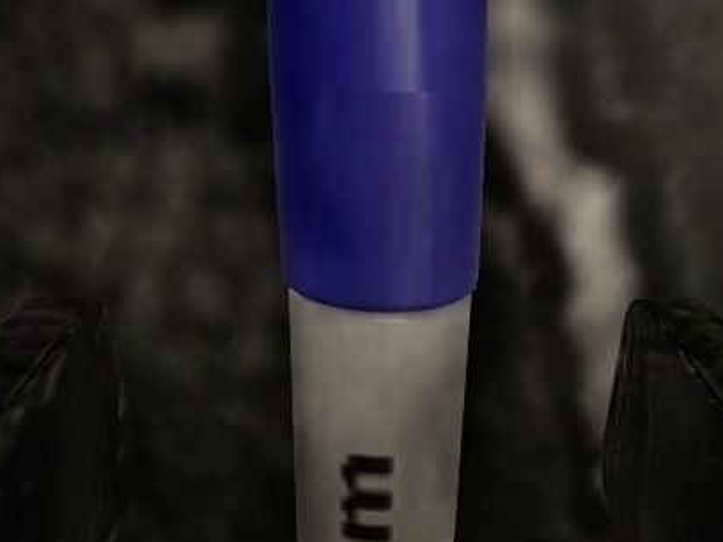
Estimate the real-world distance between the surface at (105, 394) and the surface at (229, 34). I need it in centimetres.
4.2 centimetres
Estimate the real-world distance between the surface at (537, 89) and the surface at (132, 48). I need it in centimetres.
4.6 centimetres
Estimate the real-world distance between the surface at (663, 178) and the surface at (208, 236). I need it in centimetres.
5.3 centimetres
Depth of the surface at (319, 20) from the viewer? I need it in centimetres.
6.0 centimetres
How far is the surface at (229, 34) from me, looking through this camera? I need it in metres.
0.083 metres
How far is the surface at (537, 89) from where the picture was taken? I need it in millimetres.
77 millimetres
